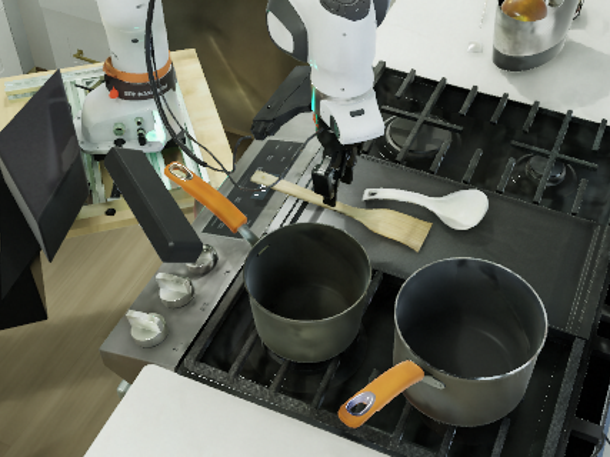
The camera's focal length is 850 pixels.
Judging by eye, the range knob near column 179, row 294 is 4.1 feet from the camera.
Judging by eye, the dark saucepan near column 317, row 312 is 4.0 feet from the camera.
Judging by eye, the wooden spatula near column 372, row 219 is 4.4 feet from the camera.
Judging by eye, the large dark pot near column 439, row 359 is 3.8 feet from the camera.
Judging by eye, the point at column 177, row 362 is 3.9 feet from the camera.
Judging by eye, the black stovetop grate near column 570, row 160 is 4.7 feet from the camera.
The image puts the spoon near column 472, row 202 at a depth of 4.4 feet.
